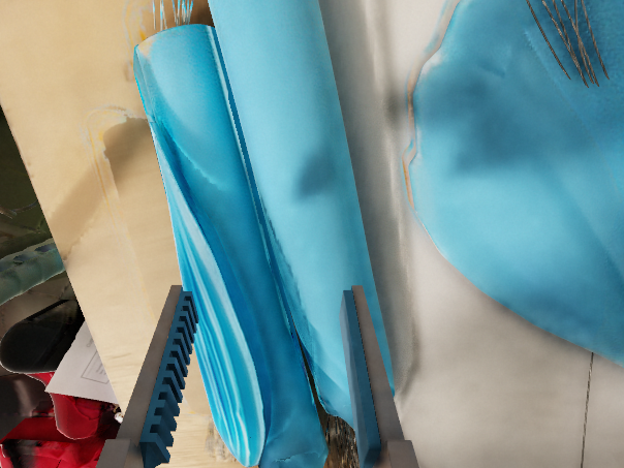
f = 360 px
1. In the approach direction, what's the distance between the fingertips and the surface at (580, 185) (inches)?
Ignoring sideways offset, the surface at (580, 185) is ahead of the fingertips along the gripper's axis by 2.1in.
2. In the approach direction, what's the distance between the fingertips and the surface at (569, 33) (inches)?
Ignoring sideways offset, the surface at (569, 33) is ahead of the fingertips along the gripper's axis by 3.7in.
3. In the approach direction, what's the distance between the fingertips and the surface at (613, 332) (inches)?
Ignoring sideways offset, the surface at (613, 332) is ahead of the fingertips along the gripper's axis by 0.8in.
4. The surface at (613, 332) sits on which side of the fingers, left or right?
To reach the surface at (613, 332), the hand has to go right.
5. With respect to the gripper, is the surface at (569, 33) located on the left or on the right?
From the hand's current position, the surface at (569, 33) is to the right.
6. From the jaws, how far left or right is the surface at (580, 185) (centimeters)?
Measured sideways from the fingers, the position of the surface at (580, 185) is 13.7cm to the right.
